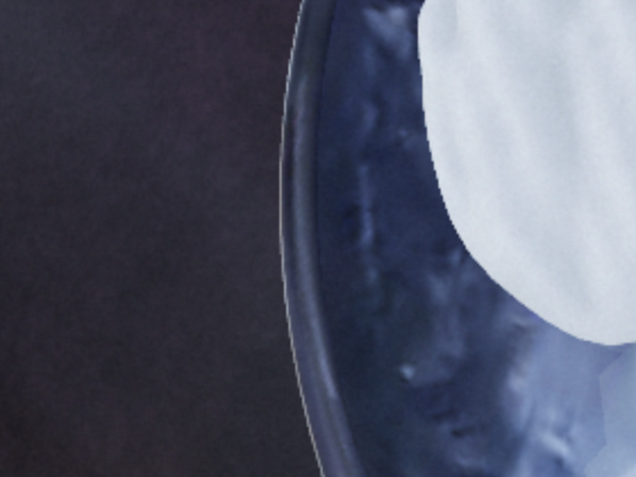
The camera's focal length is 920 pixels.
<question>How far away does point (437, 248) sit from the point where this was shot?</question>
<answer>That's 27.9 cm.</answer>
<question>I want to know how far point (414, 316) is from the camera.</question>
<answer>Point (414, 316) sits about 27.5 cm away.</answer>
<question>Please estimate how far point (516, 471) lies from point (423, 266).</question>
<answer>Around 6.6 cm.</answer>
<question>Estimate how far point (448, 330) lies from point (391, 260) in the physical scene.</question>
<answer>Best guess: 2.8 cm.</answer>
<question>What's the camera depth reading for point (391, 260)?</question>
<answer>About 28.0 cm.</answer>
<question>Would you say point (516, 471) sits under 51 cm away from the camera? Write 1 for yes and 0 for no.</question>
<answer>1</answer>
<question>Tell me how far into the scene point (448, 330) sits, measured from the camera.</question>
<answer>That's 27.2 cm.</answer>
